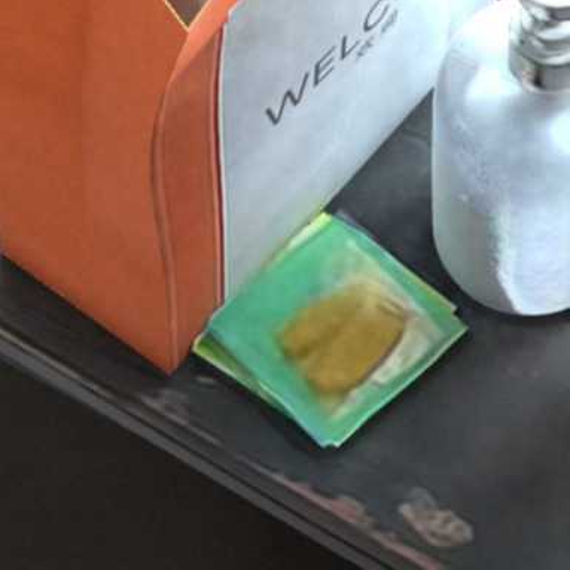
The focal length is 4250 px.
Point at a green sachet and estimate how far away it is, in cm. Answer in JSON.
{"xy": [329, 317], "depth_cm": 173.6}
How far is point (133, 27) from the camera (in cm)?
151.7
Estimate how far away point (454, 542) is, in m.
1.697
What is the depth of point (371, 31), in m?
1.661
